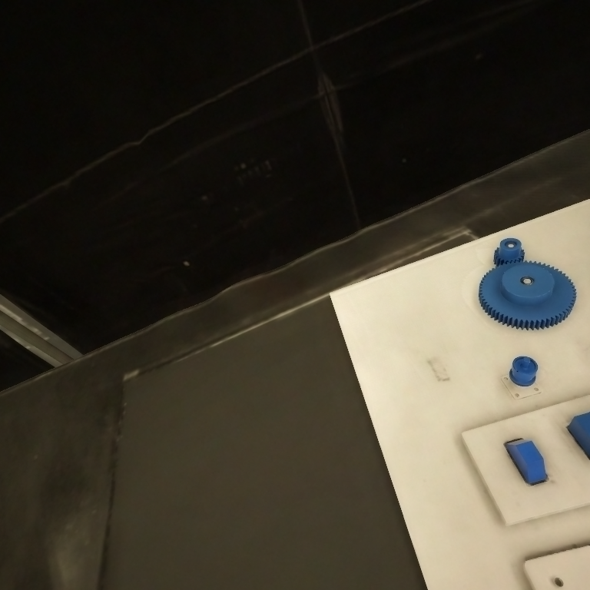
Along the viewing direction, how far away is the small blue gear at (516,255), in cm? Roughly is fine. Approx. 28 centimeters
Along the viewing direction, how far away is the small blue block at (525,460), in cm? Roughly is fine. Approx. 18 centimeters
Along the viewing direction, how far away is the spot at (279,473), in cm? Roughly is fine. Approx. 25 centimeters
Along the viewing direction, how far away is the short blue cylinder at (525,372), in cm? Roughly is fine. Approx. 21 centimeters
Along the viewing direction, how far away is the large blue gear at (538,299), in cm? Roughly is fine. Approx. 25 centimeters
Along the viewing direction, how far away is the spot at (77,507), in cm? Roughly is fine. Approx. 29 centimeters
